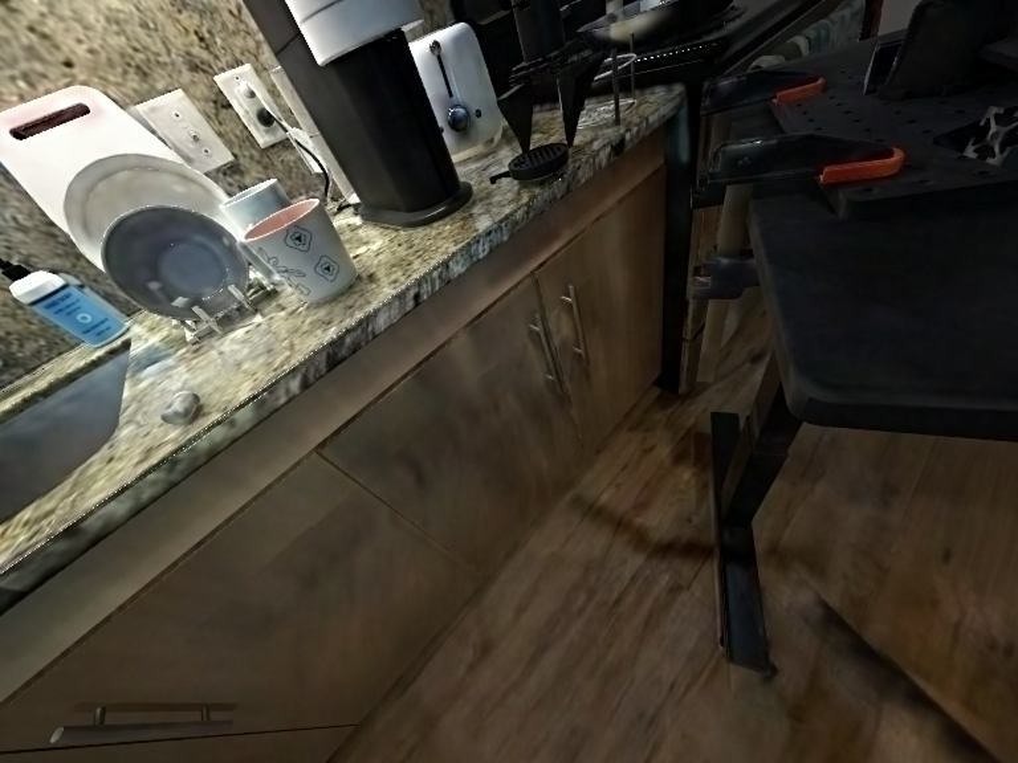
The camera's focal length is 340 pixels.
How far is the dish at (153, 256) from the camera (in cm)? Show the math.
Physical span ≈ 14.5 cm
Edges: (157, 315), (192, 210)
Span in pixels = sqrt((192 - 157)^2 + (315 - 210)^2) = 111 px
Depth = focal length * physical span / span in pixels = 340 * 14.5 / 111 = 44.4 cm
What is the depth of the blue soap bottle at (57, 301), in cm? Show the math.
Physical span ≈ 6.1 cm
Edges: (48, 317), (69, 284)
Span in pixels = sqrt((69 - 48)^2 + (317 - 284)^2) = 39 px
Depth = focal length * physical span / span in pixels = 340 * 6.1 / 39 = 53.2 cm
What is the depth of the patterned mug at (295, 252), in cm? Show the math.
Physical span ≈ 12.7 cm
Edges: (274, 214), (321, 301)
Span in pixels = sqrt((321 - 274)^2 + (301 - 214)^2) = 99 px
Depth = focal length * physical span / span in pixels = 340 * 12.7 / 99 = 43.6 cm
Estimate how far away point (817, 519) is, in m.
0.85
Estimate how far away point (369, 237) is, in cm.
57.0
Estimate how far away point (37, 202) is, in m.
0.54
